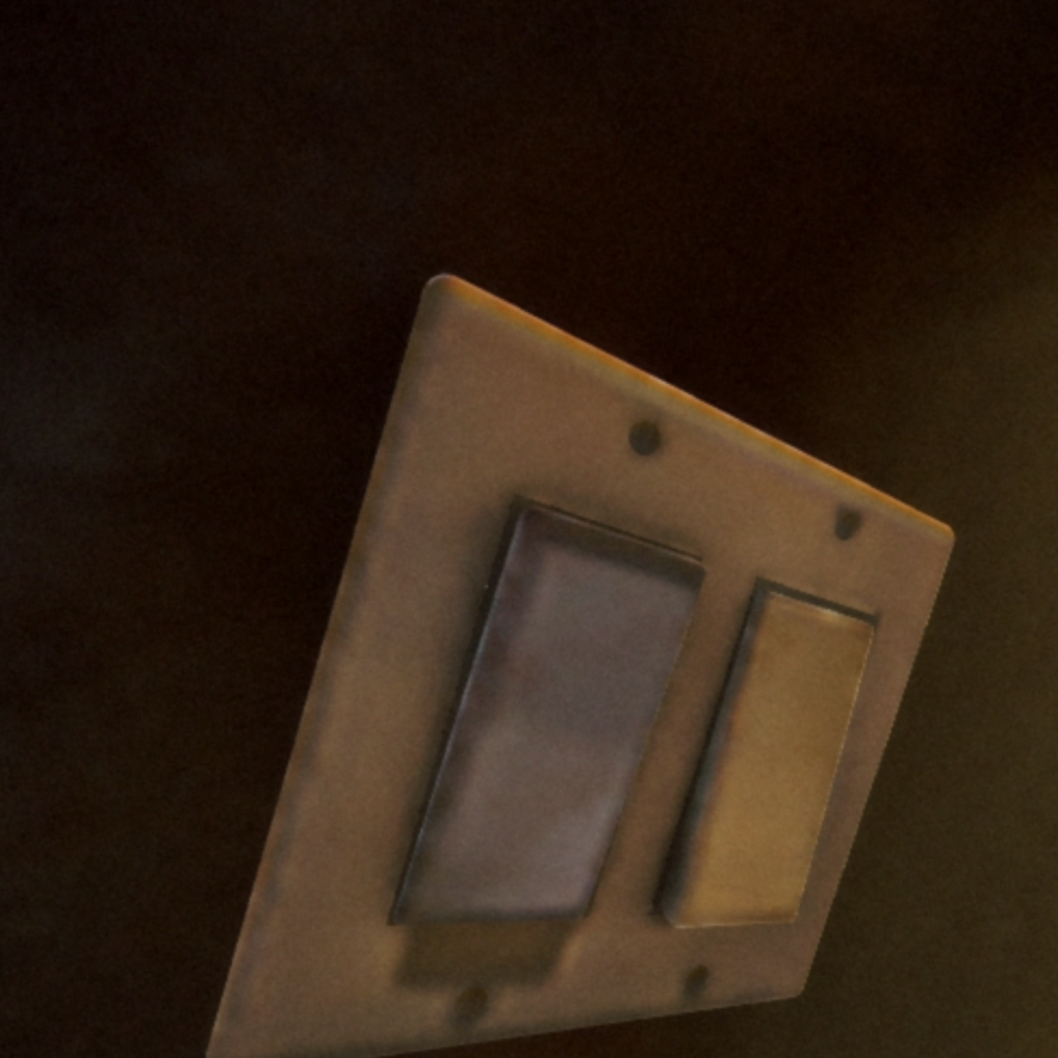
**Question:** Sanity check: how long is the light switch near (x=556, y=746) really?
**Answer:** Lengthwise, the light switch near (x=556, y=746) comes in at around 62 millimeters.

